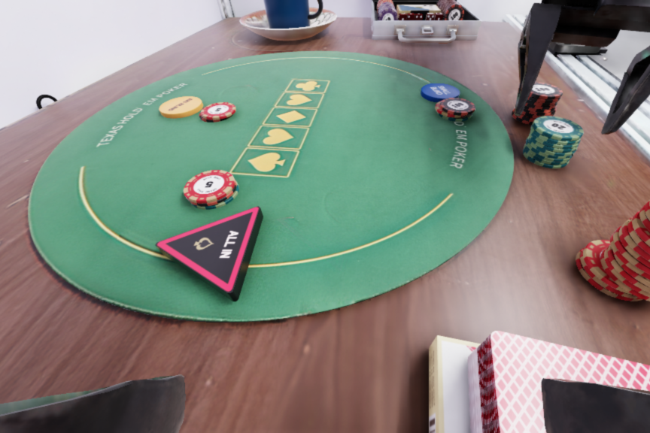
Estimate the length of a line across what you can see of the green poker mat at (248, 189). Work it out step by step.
True size ≈ 42.0 cm
Edge pixels: (27, 221), (512, 152)
Size in pixels = √((512 − 27)² + (221 − 152)²) = 490 px
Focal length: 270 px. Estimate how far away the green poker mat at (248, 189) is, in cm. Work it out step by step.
Depth = focal length × true size ÷ size in pixels = 270 × 42.0 ÷ 490 = 23.1 cm
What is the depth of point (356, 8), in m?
0.719
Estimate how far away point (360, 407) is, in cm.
12.9
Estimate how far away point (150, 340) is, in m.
0.151
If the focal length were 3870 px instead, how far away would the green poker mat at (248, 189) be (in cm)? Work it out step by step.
Depth = focal length × true size ÷ size in pixels = 3870 × 42.0 ÷ 490 = 331.7 cm
